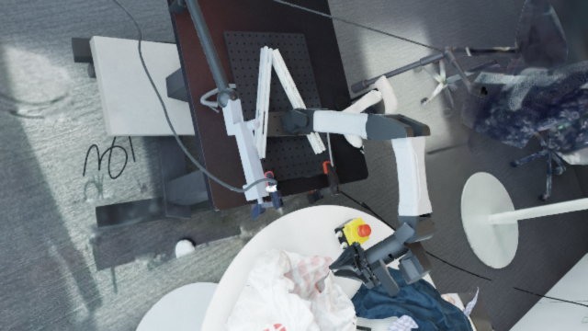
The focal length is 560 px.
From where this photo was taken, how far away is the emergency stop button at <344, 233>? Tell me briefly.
Around 5.5 ft.
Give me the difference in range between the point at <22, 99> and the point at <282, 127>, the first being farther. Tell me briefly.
About 1.4 ft.
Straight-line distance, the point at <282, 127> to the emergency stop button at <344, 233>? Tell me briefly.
Looks like 1.2 ft.
